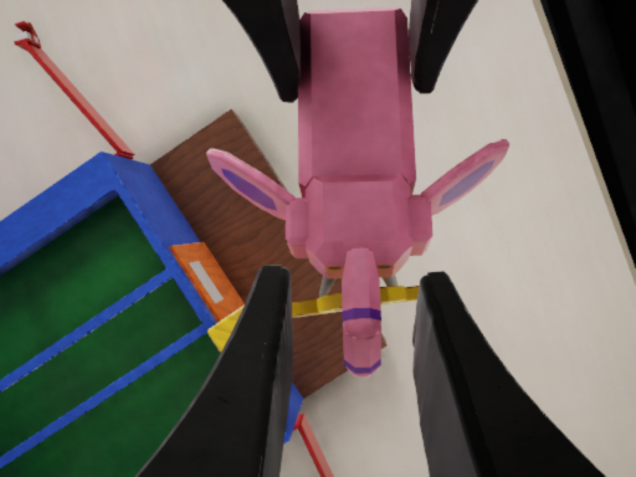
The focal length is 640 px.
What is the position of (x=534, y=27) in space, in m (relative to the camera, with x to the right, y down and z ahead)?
(0.105, -0.102, 0.310)

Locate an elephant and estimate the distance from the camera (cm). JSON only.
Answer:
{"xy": [348, 229], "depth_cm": 16.2}

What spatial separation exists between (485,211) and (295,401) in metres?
0.130

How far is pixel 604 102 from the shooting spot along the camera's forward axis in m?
0.805

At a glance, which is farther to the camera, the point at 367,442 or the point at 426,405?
the point at 367,442

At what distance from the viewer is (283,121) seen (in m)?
0.319

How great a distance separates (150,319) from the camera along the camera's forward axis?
31.2 centimetres

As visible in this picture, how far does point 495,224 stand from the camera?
12.34 inches

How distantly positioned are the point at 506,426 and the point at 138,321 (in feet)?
0.811

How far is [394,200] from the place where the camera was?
0.164 metres

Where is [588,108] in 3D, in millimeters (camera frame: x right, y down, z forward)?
(354, -170, 835)

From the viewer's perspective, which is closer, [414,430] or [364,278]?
[364,278]

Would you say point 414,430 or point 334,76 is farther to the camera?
point 414,430

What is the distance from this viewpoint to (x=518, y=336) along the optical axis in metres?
0.314

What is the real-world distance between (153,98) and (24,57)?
0.233ft

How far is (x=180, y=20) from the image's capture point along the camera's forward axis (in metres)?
0.321

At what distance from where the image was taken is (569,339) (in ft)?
1.025

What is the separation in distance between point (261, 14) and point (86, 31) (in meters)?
0.206
